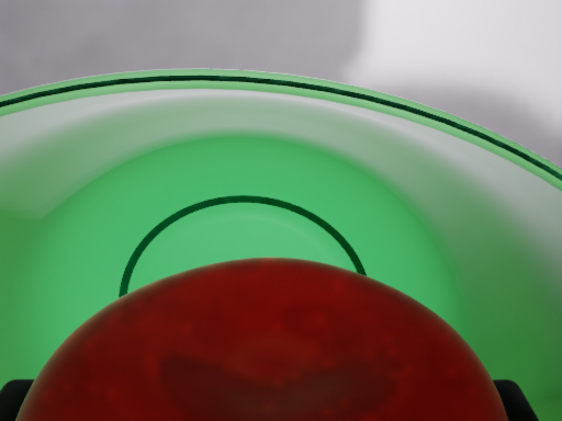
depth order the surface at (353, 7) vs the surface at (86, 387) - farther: The surface at (353, 7).
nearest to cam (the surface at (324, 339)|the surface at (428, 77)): The surface at (324, 339).
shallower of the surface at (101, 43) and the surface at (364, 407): The surface at (364, 407).
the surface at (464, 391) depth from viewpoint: 8.1 cm.
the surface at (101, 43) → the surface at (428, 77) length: 7.6 cm.
